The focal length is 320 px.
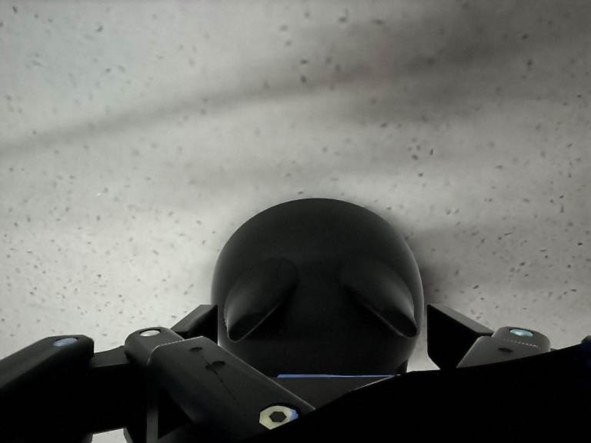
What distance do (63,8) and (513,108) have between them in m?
0.211

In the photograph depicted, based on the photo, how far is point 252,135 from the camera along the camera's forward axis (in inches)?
6.25

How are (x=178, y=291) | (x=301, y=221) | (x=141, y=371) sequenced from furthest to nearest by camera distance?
(x=178, y=291) > (x=301, y=221) > (x=141, y=371)

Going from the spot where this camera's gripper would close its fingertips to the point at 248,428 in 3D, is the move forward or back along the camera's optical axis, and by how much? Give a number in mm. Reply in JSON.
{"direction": "back", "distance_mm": 103}

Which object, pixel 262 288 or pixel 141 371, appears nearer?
pixel 141 371

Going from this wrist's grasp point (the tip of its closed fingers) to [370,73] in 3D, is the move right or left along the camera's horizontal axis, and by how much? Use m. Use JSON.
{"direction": "right", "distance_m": 0.024}

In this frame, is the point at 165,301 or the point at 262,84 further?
the point at 165,301

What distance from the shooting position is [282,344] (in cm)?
13.4

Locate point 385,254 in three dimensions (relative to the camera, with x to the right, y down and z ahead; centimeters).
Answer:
(4.2, 1.5, 14.7)

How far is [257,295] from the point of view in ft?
0.413

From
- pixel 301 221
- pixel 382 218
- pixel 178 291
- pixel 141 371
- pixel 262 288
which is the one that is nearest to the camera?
pixel 141 371

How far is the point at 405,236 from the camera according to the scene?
7.01 inches

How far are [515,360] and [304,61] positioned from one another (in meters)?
0.155

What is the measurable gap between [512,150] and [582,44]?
0.051 metres

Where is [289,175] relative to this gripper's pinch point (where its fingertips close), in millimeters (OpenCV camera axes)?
(-14, -68, 24)

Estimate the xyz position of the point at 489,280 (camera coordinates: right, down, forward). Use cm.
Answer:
(11.4, 3.5, 18.8)

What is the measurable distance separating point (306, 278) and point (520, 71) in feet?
0.451

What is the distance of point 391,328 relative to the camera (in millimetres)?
137

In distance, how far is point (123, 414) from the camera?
7.7cm

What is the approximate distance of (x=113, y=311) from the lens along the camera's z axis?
0.197 m

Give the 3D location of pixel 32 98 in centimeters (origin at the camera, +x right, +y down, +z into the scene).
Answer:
(-12.7, -5.9, 15.3)

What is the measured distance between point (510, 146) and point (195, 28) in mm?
161

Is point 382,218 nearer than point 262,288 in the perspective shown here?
No

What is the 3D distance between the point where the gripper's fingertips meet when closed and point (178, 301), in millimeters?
98

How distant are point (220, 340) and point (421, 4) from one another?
181mm

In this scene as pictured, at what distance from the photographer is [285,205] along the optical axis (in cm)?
16.4

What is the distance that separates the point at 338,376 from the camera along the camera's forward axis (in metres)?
0.067
